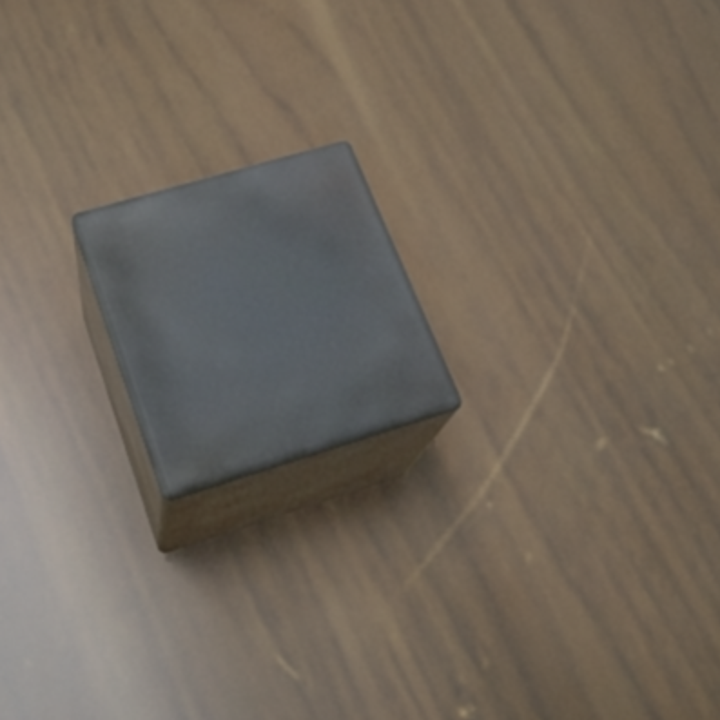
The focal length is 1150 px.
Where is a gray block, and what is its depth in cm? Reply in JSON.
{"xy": [309, 372], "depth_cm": 19.9}
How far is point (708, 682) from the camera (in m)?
0.23
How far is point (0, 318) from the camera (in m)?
0.25
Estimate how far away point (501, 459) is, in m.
0.24
